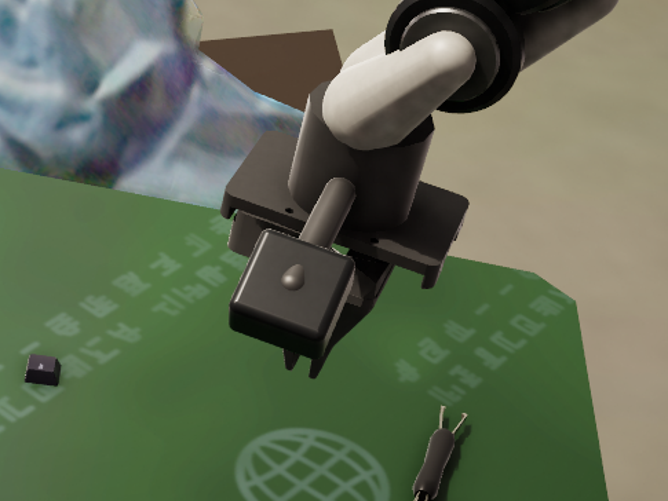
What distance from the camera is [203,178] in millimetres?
1394

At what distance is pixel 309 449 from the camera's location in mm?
995

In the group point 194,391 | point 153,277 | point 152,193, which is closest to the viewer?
point 194,391

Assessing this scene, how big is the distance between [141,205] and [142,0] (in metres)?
0.42

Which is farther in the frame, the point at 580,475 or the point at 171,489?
the point at 580,475

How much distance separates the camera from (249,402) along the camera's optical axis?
1.02 meters

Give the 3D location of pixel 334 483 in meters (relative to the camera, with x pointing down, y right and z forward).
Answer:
(0.125, 0.000, 0.978)

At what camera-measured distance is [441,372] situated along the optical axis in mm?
1067

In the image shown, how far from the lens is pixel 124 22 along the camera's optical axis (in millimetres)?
1469

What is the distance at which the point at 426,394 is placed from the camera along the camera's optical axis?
1049 mm

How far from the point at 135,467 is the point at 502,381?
234 mm

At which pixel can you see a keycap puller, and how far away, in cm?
[434,460], 99.0 cm

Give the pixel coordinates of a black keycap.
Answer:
(48, 373)

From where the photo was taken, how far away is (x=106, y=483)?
0.95m

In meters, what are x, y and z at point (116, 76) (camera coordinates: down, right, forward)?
(-0.135, -0.169, 1.412)

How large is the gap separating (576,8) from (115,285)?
16.67 inches

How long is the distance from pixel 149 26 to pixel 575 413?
593 millimetres

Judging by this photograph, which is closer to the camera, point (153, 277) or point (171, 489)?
point (171, 489)

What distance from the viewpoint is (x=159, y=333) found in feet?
3.44
